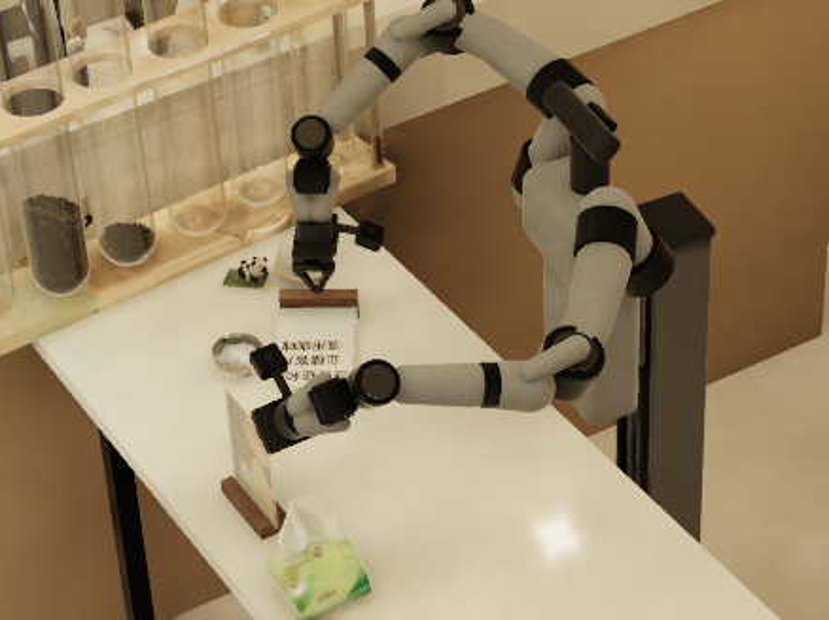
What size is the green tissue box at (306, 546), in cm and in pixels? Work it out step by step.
True size ≈ 15.9 cm
Edge pixels: (289, 505), (332, 608)
Size in the image = √((332 - 289)² + (608 - 505)²) = 112 px
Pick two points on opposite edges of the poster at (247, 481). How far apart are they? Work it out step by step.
True size ≈ 23.1 cm
Edge pixels: (224, 389), (263, 539)
Size in the image = √((263 - 224)² + (539 - 389)²) = 155 px
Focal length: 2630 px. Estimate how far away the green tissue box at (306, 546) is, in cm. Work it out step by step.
Distance = focal length × true size / size in the image = 2630 × 15.9 / 112 = 373.4 cm
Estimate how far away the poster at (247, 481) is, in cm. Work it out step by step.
Distance = focal length × true size / size in the image = 2630 × 23.1 / 155 = 392.0 cm
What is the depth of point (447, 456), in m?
4.01
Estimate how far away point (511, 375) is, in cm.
357.4
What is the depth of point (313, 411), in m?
3.60
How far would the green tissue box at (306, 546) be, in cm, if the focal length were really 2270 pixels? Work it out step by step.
Distance = focal length × true size / size in the image = 2270 × 15.9 / 112 = 322.3 cm
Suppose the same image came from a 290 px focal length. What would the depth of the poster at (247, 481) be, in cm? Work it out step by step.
Distance = focal length × true size / size in the image = 290 × 23.1 / 155 = 43.2 cm
